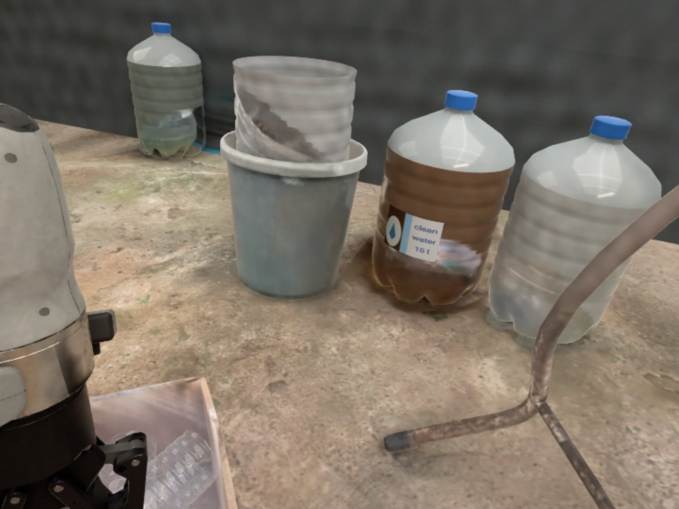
What's the camera's distance to the furniture located at (588, 286)? Round it. Approximately 47 centimeters.
What's the camera's distance to the large greenish water bottle located at (167, 113)? Round it. Approximately 155 centimeters.
What's the camera's distance to the grey plastic bucket located at (272, 216)? Round it. Approximately 87 centimeters.
